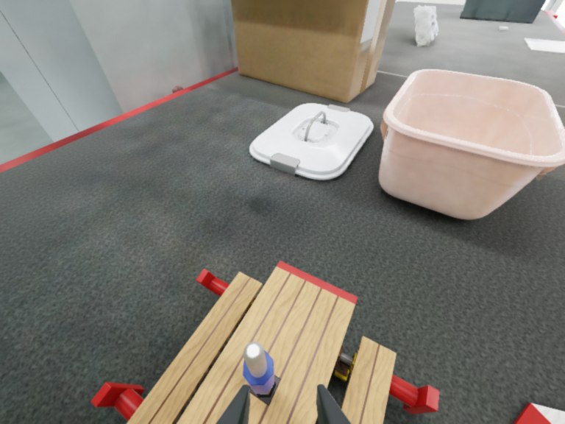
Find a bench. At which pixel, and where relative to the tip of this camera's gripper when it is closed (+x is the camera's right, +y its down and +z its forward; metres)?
[361, 393], offset (0.065, 0.071, 0.099)

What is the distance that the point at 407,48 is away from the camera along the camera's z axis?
1.19 m

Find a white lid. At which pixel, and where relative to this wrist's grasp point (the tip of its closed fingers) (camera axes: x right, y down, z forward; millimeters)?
(321,129), offset (93, -276, 483)

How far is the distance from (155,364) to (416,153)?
426 millimetres

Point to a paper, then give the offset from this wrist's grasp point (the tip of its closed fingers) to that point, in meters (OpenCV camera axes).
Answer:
[547, 46], offset (1.332, -0.911, 1.112)

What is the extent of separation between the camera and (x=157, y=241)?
37.8cm

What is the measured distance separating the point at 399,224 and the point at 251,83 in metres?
0.73

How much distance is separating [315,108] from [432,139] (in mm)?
411

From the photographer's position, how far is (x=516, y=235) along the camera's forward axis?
1.263 feet

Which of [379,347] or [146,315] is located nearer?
[379,347]

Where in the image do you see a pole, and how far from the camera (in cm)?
[264, 377], 11.8 cm

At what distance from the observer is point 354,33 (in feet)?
2.02

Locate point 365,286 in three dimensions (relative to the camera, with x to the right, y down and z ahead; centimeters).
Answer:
(11.2, 10.1, 32.5)

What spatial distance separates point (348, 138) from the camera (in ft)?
1.81

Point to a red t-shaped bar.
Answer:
(406,393)

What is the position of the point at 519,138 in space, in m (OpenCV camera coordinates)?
(0.410, -0.128, 0.418)

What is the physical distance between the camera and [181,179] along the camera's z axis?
485 mm

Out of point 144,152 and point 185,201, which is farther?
point 144,152

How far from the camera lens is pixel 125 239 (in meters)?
0.38

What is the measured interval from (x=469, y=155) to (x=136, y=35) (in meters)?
0.94

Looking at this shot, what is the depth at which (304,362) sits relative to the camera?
168 millimetres

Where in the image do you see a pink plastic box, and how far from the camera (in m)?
[454, 150], 0.320 m

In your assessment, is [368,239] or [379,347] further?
[368,239]
